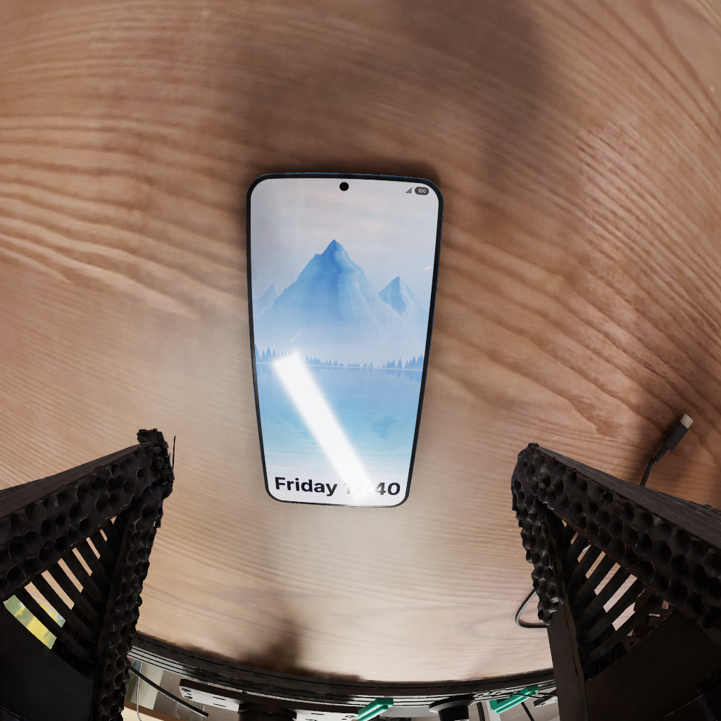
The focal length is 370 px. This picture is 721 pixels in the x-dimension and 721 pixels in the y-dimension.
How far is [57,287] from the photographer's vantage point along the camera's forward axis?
0.143 m

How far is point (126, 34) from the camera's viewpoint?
9.7 centimetres

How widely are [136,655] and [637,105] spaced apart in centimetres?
63.5

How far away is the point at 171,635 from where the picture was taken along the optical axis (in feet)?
0.917

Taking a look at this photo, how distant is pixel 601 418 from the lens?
0.182 metres

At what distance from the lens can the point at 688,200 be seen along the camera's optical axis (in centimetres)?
13.2

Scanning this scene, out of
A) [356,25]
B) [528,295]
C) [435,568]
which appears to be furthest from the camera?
[435,568]

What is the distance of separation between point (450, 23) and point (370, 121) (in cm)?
6.0

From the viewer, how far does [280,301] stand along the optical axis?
5.64 inches

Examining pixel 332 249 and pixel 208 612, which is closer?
pixel 332 249

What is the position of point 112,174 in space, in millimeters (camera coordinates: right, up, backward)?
(-110, 82, -125)

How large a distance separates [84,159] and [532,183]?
0.201 metres

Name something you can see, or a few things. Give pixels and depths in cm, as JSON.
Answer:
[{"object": "cable plug", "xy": [667, 441], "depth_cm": 18.7}, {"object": "blue phone", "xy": [344, 370], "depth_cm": 15.5}]

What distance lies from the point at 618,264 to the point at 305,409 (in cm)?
16.6

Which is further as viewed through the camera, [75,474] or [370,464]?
[370,464]

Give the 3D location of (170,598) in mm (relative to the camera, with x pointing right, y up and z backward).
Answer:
(-163, -204, -245)

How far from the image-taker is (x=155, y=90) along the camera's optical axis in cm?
11.2

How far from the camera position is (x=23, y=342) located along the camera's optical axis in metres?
0.153
